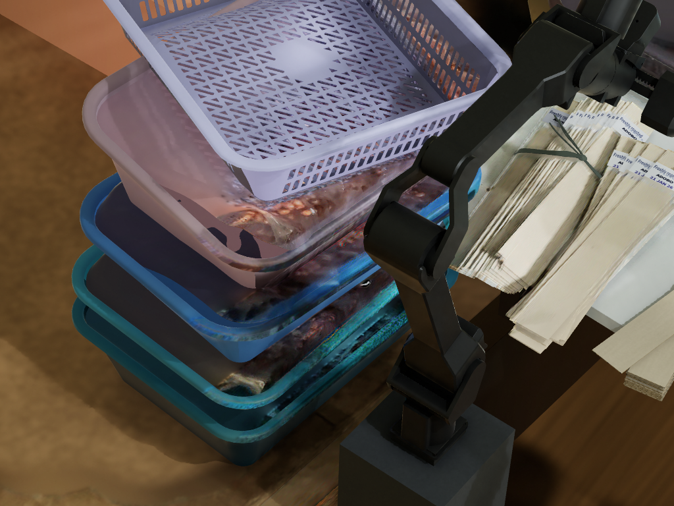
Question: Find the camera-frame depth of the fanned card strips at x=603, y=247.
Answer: The distance from the camera to the fanned card strips at x=603, y=247 is 231 cm.

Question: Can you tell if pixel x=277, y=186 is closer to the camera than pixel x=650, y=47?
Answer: Yes

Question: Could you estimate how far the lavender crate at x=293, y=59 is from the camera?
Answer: From where the picture was taken, the lavender crate at x=293, y=59 is about 217 cm away.

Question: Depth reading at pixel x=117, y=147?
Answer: Along the camera's viewing axis, pixel x=117, y=147 is 211 cm out.

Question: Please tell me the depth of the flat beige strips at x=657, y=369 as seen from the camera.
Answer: The flat beige strips at x=657, y=369 are at a depth of 219 cm.

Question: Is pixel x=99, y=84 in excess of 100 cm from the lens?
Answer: Yes

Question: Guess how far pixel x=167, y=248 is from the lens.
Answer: The camera is separated from pixel x=167, y=248 by 218 cm.

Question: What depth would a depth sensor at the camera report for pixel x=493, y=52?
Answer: The estimated depth of pixel x=493, y=52 from the camera is 208 cm.

